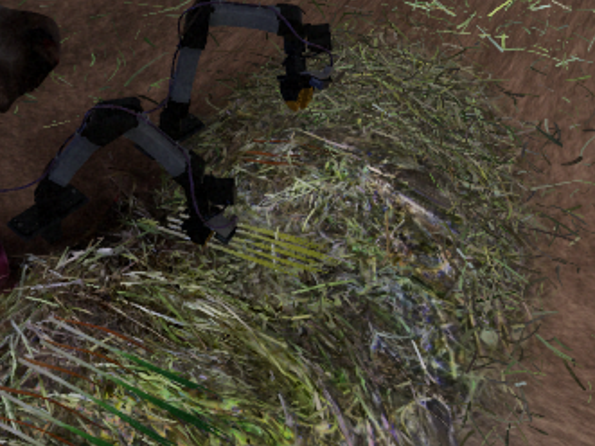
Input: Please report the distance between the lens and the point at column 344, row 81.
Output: Roughly 9.5 feet.
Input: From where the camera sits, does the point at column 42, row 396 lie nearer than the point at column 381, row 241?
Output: Yes.
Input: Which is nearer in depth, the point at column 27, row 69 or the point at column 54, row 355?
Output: The point at column 54, row 355.
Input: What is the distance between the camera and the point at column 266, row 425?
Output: Roughly 6.7 feet.
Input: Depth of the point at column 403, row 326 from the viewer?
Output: Roughly 7.5 feet.
